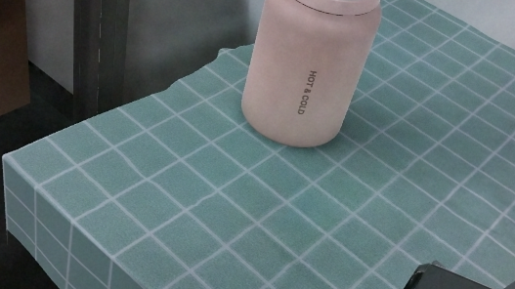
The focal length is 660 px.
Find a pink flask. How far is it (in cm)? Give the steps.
Position in the image: (301, 21)
Opposite edges: (257, 34), (367, 58)
Apparent span = √((367 − 257)² + (58 − 34)²) = 113 px
True span ≈ 10.2 cm
Distance from the camera = focal length × true span / apparent span = 660 × 10.2 / 113 = 59.6 cm
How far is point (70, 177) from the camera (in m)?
0.57
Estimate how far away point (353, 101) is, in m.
0.72
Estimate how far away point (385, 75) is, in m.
0.77
